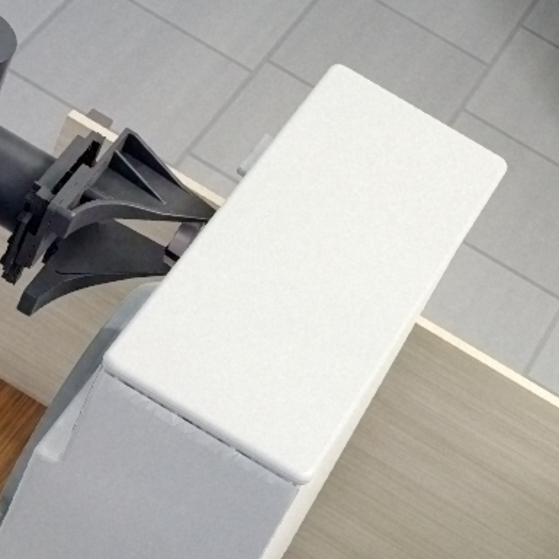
- pixel column 215, row 241 depth (from camera): 1.56 m
- depth to the washing machine at column 264, row 370: 1.49 m
- pixel column 121, row 508 range from camera: 1.51 m
